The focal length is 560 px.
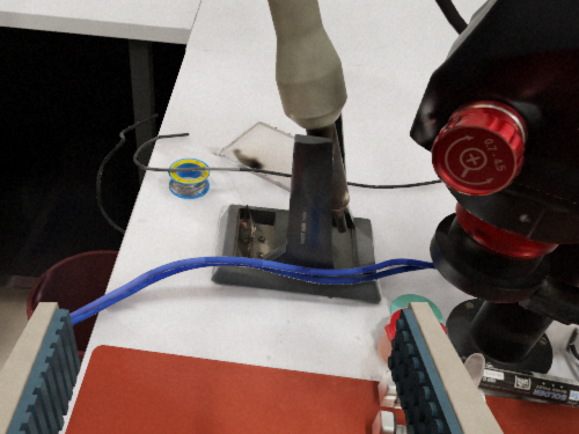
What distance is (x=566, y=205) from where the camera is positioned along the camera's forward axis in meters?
0.261

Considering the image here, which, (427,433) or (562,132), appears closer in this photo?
(427,433)

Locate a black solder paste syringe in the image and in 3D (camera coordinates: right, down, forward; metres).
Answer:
(563, 395), at (0.190, 0.125, 0.407)

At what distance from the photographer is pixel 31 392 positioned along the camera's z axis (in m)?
0.102

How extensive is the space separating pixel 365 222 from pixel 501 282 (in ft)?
0.645

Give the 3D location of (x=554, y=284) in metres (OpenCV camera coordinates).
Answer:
(0.150, 0.039, 0.336)

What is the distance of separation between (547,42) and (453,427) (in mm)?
167

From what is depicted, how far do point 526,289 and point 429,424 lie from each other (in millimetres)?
230

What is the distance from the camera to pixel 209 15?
2.740 ft

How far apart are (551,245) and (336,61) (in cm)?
16.7

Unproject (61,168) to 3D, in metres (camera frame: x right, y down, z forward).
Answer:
(-0.627, -0.135, 1.483)

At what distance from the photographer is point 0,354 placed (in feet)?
3.936

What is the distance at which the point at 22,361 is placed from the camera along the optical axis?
10.7cm

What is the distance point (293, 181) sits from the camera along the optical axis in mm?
393

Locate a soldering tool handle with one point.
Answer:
(293, 13)

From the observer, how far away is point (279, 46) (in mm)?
361

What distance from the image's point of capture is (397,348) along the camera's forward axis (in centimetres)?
13.3

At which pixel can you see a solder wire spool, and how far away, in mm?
(197, 190), 532 mm

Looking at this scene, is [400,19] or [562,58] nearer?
[562,58]
